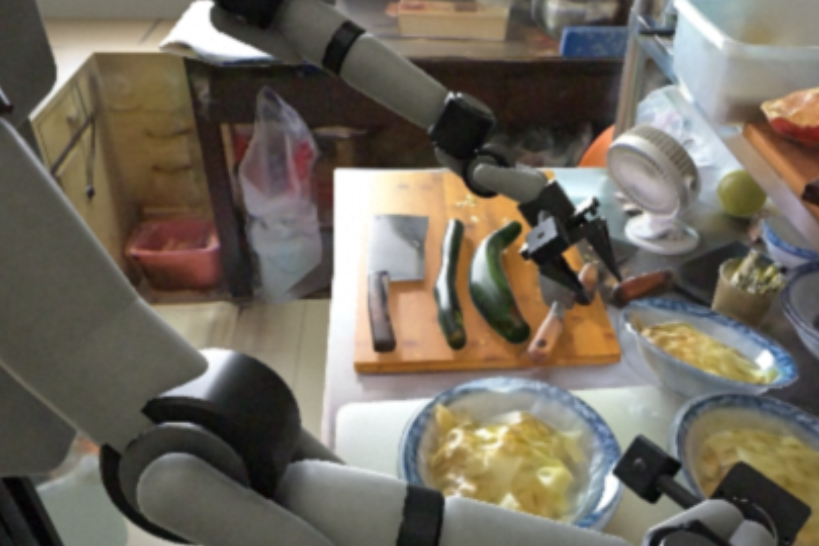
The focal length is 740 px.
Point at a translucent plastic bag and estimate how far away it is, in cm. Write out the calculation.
Pixel: (282, 178)
Edge pixels: (275, 95), (283, 293)
Apparent span = √((283 − 275)² + (293 − 95)²) = 198 px
True span ≈ 56.2 cm
Distance from the camera = focal length × true span / apparent span = 740 × 56.2 / 198 = 210.0 cm
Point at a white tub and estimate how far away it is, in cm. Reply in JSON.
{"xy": [749, 51], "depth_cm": 79.0}
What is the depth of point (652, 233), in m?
1.18
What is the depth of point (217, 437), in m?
0.36
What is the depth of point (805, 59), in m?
0.80
